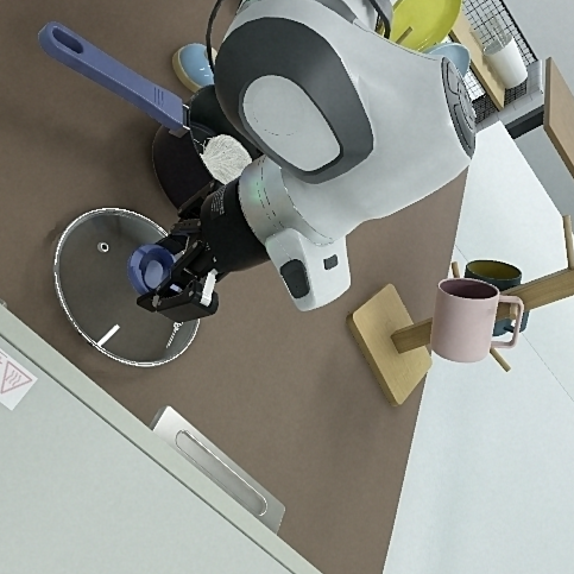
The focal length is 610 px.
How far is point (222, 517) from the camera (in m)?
0.400
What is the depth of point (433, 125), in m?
0.381
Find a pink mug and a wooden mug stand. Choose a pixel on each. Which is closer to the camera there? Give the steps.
Pink mug: at (454, 303), depth ≈ 80.5 cm
Wooden mug stand: at (374, 326), depth ≈ 94.8 cm
Comparison: 80.5 < 94.8
Closer to the camera: pink mug
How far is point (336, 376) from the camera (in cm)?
86.2
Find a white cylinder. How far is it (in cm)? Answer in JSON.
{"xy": [511, 62], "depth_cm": 139.2}
